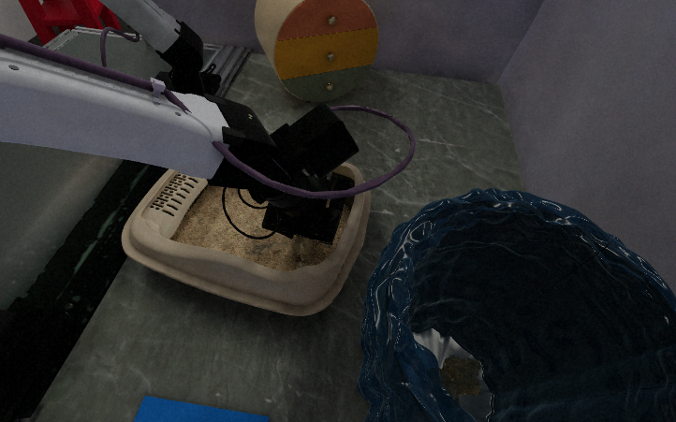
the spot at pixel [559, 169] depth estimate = 23.3 inches
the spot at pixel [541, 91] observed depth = 28.0 inches
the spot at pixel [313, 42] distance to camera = 27.8 inches
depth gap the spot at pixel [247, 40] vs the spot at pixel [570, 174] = 16.1 inches
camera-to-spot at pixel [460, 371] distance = 17.6 inches
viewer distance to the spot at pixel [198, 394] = 17.4 inches
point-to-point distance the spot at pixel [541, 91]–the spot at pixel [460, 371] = 23.8 inches
